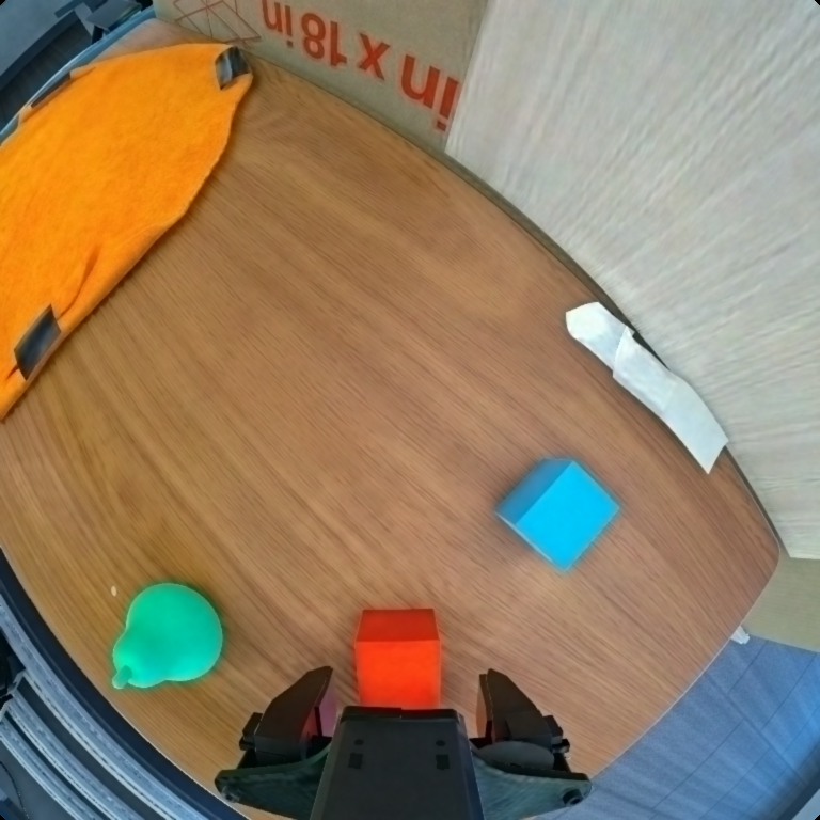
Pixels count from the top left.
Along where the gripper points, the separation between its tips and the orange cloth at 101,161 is 11 millimetres.
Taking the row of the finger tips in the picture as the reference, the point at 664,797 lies below it.
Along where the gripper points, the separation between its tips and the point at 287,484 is 16 millimetres.
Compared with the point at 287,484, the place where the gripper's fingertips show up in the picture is lower.
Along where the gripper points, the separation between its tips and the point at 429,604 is 17 millimetres.
